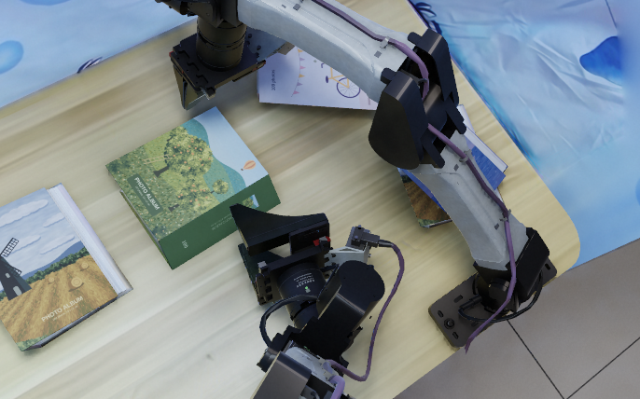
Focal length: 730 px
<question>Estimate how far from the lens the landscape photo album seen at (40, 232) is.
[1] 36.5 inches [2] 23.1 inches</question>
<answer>1</answer>
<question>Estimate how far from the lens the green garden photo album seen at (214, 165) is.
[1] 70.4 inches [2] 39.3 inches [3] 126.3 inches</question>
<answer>2</answer>
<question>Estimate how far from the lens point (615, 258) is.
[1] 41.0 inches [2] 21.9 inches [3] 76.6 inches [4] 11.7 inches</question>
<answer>3</answer>
